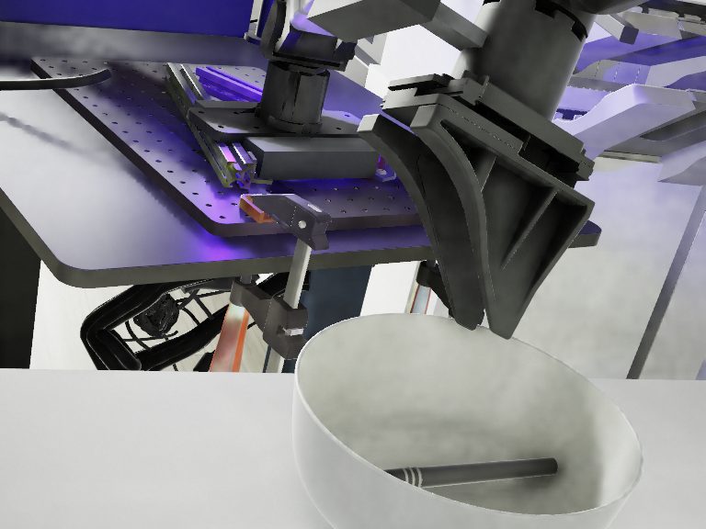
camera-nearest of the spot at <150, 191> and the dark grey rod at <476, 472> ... the dark grey rod at <476, 472>
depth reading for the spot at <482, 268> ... 20.5in
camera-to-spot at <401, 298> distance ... 67.7in
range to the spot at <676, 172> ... 65.5in
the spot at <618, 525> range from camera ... 22.2in
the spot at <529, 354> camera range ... 22.8in
